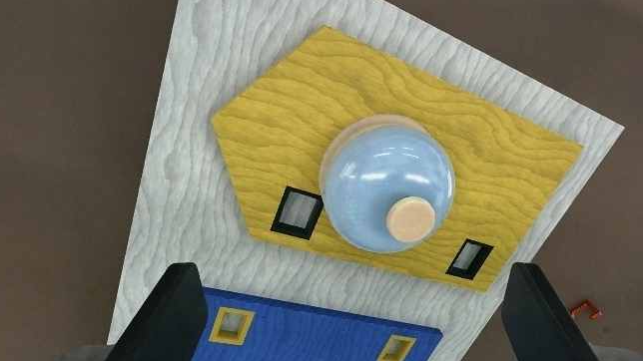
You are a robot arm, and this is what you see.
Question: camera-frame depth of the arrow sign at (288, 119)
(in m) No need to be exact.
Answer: 0.17 metres

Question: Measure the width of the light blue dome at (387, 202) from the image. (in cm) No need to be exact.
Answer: 6 centimetres

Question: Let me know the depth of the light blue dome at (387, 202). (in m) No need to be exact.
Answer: 0.16 metres

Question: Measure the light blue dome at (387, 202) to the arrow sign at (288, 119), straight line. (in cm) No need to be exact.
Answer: 6 centimetres

